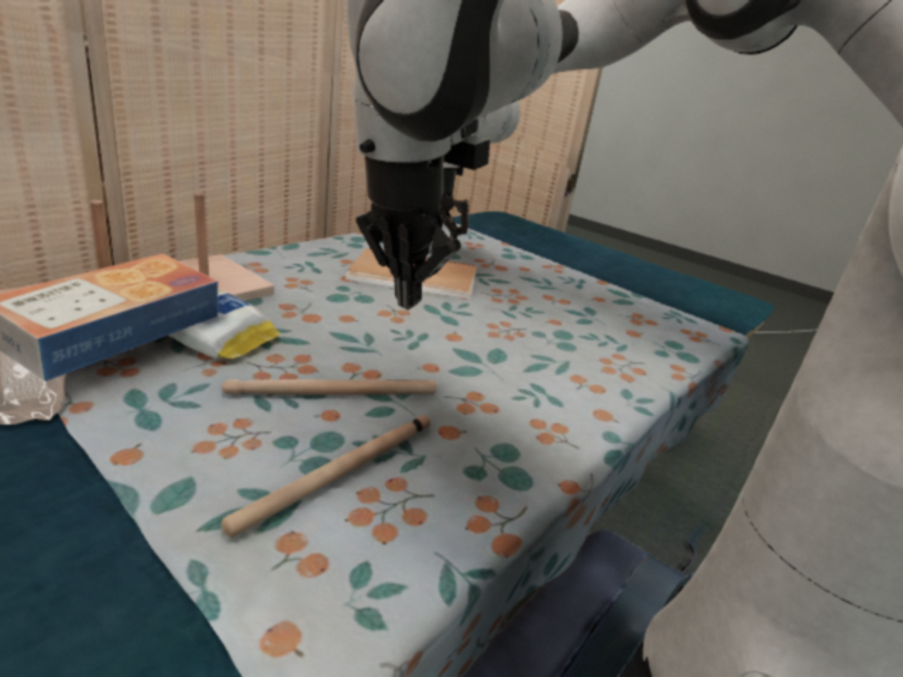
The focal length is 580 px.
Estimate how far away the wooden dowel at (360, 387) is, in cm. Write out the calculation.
Actual size: about 23.5 cm
Endpoints: (221, 387), (437, 387)
Size in the image = 437 - 221 = 216 px
Distance = focal length * actual size / size in the image = 580 * 23.5 / 216 = 63.1 cm
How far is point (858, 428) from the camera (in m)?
0.260
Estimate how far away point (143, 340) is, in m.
0.625
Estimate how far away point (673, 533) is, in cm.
160.7
